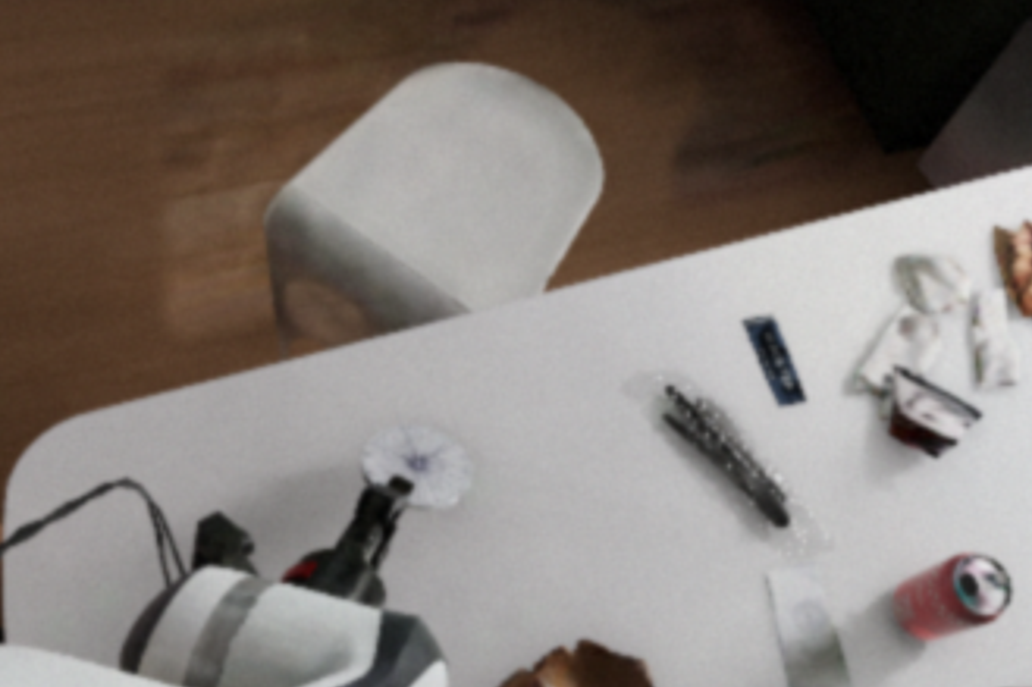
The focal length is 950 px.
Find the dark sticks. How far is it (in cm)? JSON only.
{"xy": [748, 490], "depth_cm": 97.0}
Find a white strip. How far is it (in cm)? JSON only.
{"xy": [798, 610], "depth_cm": 93.8}
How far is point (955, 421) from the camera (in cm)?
103.3
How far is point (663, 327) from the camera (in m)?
1.047
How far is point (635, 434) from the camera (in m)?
0.987
